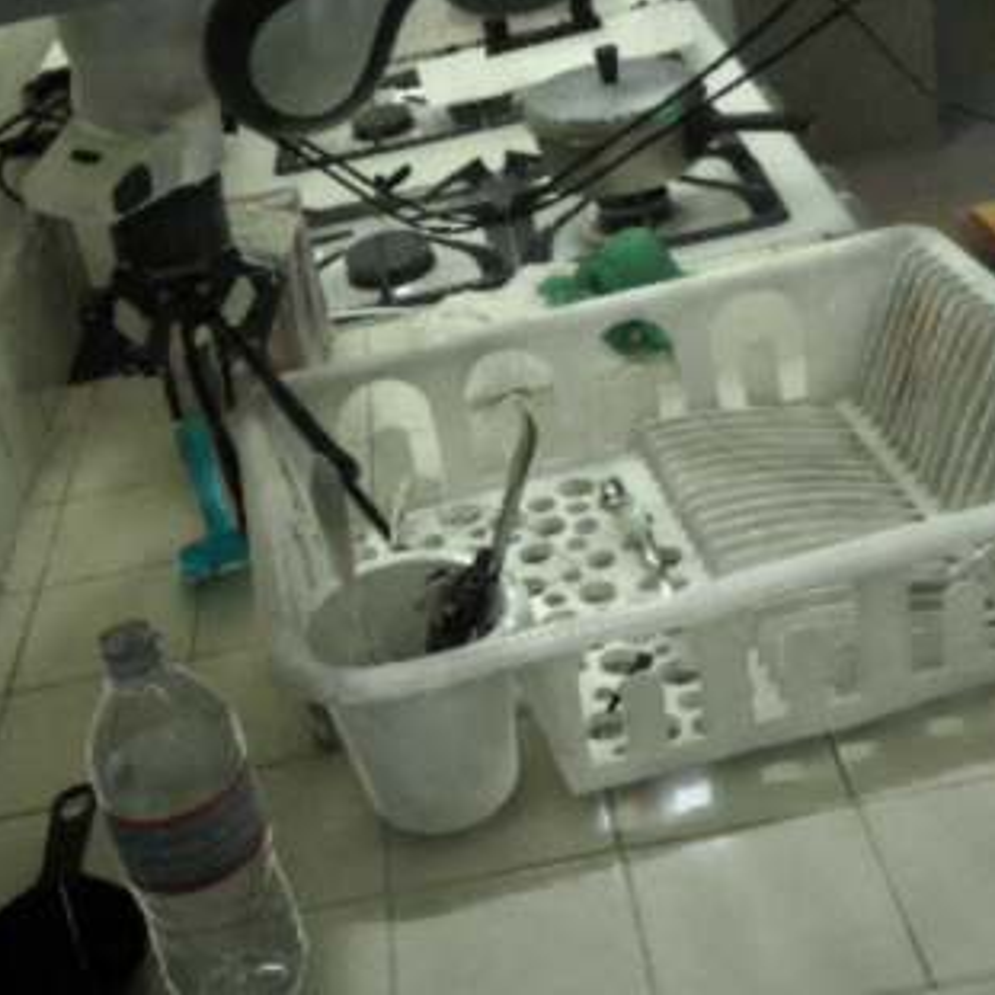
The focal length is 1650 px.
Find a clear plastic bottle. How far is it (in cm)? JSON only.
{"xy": [209, 855], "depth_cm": 66.1}
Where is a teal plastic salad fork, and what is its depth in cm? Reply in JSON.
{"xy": [196, 561], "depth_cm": 104.4}
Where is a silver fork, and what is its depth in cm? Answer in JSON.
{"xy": [644, 539], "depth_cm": 94.2}
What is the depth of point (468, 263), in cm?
150.1
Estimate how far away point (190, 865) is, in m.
0.660
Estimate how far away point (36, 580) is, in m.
1.077
